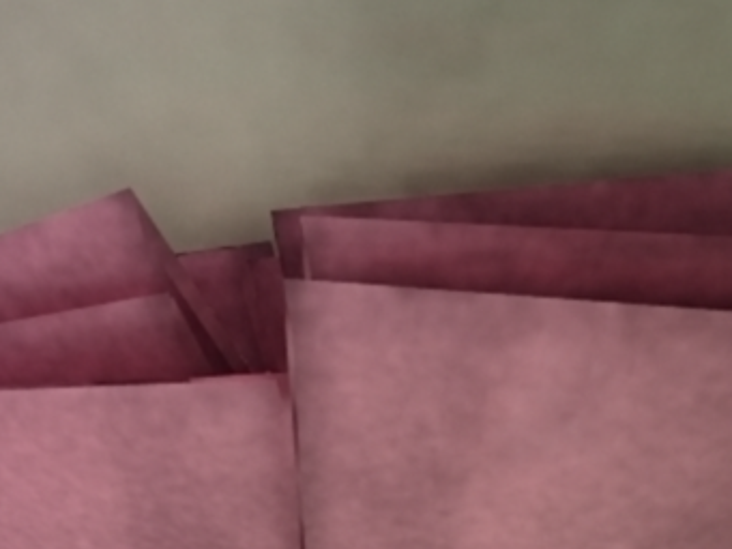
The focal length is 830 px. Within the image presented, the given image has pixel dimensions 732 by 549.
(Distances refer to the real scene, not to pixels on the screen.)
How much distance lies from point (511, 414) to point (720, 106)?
6.0 centimetres

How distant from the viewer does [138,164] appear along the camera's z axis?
144mm

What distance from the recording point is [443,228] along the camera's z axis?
99 millimetres

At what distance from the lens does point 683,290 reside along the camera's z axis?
98mm

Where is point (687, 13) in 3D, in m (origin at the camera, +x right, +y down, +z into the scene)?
(0.045, -0.036, 0.120)

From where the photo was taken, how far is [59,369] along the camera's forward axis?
11.6cm

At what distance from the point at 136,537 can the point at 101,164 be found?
0.211 ft

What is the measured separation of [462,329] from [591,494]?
1.16 inches

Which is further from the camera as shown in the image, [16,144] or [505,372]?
[16,144]

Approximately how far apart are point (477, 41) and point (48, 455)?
8.7cm

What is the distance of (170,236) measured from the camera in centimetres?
14.9

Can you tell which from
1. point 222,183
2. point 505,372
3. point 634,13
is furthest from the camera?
point 222,183

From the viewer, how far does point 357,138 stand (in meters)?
0.135

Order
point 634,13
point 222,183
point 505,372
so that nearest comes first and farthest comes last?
point 505,372 < point 634,13 < point 222,183

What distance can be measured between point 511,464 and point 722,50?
67 mm

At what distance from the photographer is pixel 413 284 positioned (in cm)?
10.2

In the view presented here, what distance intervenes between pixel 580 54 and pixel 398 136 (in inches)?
1.16

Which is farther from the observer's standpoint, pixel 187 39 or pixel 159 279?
pixel 187 39

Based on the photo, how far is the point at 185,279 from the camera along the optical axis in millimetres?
112

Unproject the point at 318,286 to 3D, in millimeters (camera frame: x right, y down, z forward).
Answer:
(-5, 1, 92)

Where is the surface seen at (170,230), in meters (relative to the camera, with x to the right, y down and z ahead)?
(-0.035, -0.008, 0.148)

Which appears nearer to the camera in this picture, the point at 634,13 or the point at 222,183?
the point at 634,13

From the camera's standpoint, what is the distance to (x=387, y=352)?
0.307ft
